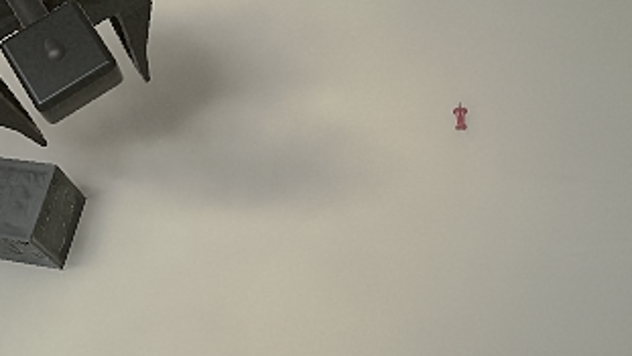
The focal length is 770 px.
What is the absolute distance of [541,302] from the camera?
461mm

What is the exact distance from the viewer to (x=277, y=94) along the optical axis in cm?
54.1

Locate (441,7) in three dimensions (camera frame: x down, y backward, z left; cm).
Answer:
(-12.1, -55.7, -8.7)

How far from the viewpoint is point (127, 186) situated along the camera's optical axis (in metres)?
0.522

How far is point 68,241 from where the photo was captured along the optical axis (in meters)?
0.505

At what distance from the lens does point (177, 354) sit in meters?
0.467

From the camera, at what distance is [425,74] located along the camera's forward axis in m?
0.535

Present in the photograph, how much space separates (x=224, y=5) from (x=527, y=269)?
0.288m

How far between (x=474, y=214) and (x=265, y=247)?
0.426 ft

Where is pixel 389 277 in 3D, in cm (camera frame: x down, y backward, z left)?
(6.0, -47.6, -4.2)

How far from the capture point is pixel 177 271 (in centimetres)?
49.1

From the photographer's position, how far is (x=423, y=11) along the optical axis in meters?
0.557

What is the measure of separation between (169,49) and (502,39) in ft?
0.777
